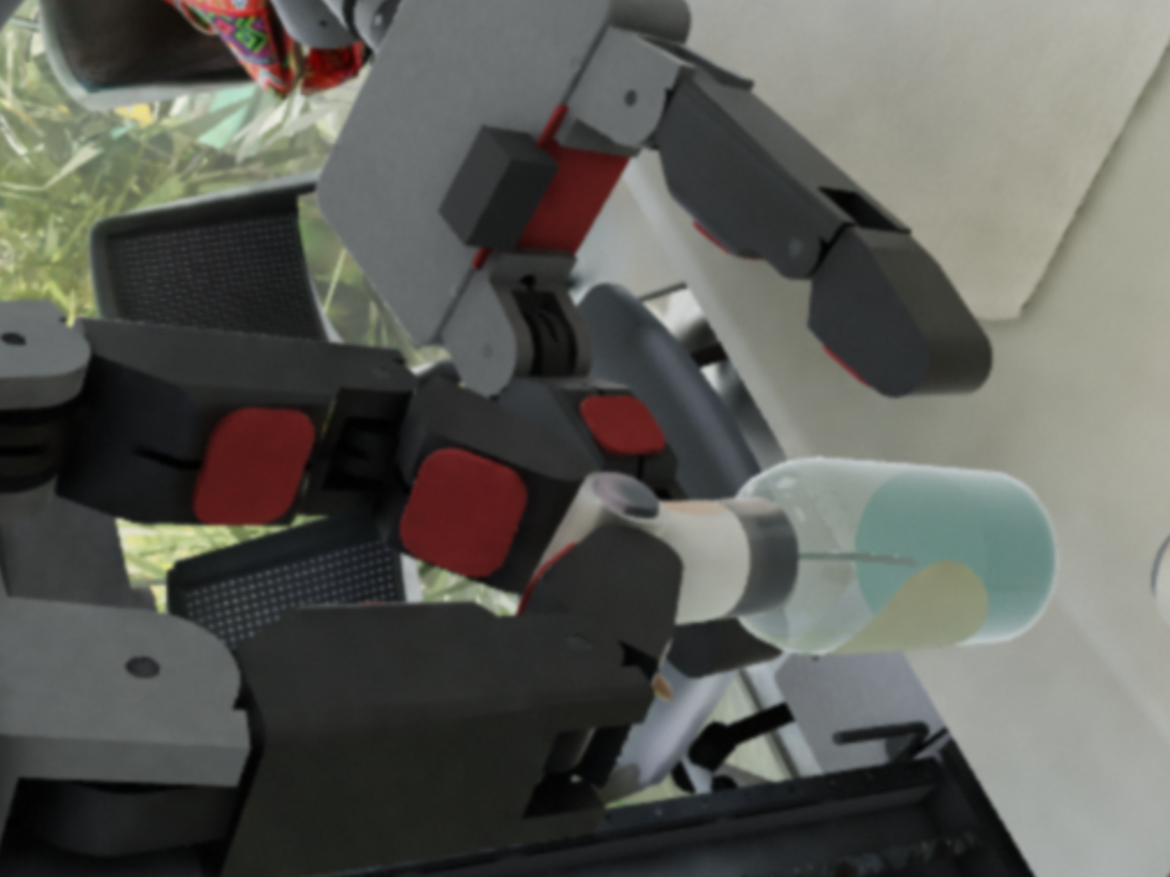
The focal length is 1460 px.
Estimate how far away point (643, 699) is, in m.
0.317
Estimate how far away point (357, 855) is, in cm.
29.0
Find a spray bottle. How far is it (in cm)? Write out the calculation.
Position in the image: (946, 561)
Endpoints: (896, 463), (899, 650)
Apparent size = √((899 − 896)² + (650 − 463)²) = 187 px
Real size ≈ 6.0 cm
Distance from the camera = focal length × real size / apparent size = 1460 × 6.0 / 187 = 46.8 cm
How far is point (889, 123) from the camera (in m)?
0.676
